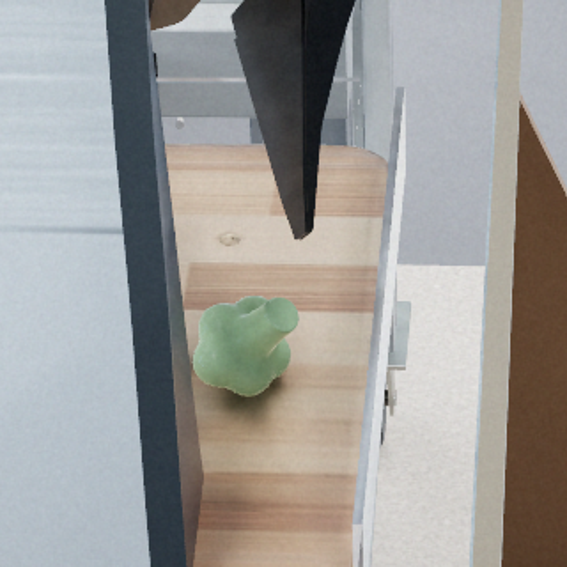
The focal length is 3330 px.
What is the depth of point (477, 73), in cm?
228.1
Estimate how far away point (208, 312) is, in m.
1.058
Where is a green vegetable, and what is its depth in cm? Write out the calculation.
Pixel: (229, 337)
Edge pixels: (234, 393), (254, 296)
Apparent span = √((254 − 234)² + (393 − 296)²) = 99 px
Physical span ≈ 3.2 cm
Distance from the camera = focal length × physical span ÷ apparent span = 3330 × 3.2 ÷ 99 = 107.6 cm
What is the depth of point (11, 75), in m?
0.895
